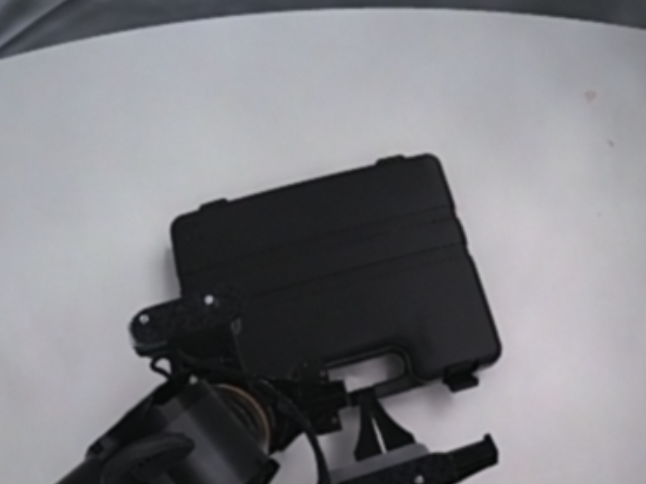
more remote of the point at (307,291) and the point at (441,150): The point at (441,150)
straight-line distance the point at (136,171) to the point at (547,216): 452 millimeters
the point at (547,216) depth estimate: 561 millimeters
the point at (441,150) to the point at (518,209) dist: 105 millimeters
